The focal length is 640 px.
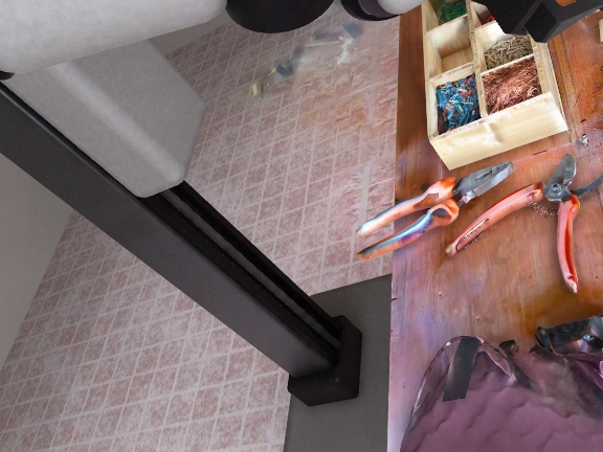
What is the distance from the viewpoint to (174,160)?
0.85 metres

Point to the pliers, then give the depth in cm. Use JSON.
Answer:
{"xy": [438, 196], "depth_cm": 69.7}

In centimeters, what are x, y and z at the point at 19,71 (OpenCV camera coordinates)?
(-14.6, -8.0, 34.3)

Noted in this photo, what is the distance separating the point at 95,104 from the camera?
771 millimetres

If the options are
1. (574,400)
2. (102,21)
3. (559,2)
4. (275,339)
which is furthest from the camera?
(275,339)

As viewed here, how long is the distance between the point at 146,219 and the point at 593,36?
65.8 centimetres

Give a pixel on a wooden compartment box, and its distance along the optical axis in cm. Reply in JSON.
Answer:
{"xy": [538, 118], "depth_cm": 66.7}

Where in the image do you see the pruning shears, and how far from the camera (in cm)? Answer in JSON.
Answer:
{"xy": [559, 195], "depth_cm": 61.6}

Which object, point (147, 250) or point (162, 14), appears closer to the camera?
point (162, 14)

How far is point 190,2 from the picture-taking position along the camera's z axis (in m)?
0.32

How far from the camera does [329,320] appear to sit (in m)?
1.30

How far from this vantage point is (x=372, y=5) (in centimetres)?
34.0

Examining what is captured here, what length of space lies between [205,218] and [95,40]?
29.98 inches

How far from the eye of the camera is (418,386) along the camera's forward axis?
1.947ft

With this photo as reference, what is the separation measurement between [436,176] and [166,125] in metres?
0.36

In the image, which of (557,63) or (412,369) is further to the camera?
(557,63)

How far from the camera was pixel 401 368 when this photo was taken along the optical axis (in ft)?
2.02

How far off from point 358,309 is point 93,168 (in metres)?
0.74

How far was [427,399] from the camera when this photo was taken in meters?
0.53

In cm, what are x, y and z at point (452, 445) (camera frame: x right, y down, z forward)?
(11.5, 16.7, 48.4)
